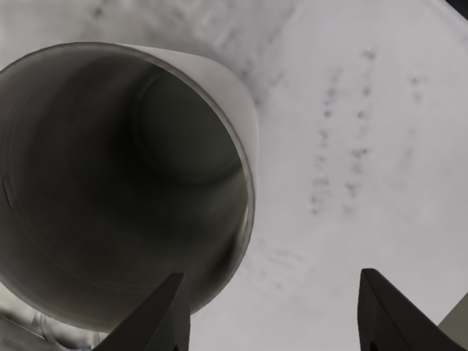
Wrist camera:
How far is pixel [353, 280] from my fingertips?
15.5 cm
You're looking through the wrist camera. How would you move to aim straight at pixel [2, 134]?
left: 8.1 cm, up: 0.8 cm
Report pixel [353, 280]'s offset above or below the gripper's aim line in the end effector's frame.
down: 9.8 cm
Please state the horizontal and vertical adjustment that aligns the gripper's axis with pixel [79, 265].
left: 6.5 cm, down: 3.8 cm
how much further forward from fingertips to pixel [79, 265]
5.4 cm
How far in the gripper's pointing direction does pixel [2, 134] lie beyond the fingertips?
6.1 cm
